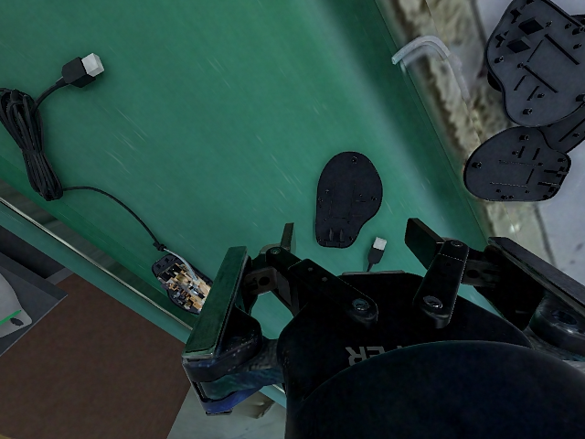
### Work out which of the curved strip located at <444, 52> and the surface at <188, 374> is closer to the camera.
The surface at <188, 374>.

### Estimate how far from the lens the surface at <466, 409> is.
Around 2.7 centimetres.

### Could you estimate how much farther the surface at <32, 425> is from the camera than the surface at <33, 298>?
Around 9.2 centimetres.

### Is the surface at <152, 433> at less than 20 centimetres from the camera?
Nope.

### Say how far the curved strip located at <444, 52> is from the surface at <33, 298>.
Around 53.8 centimetres.

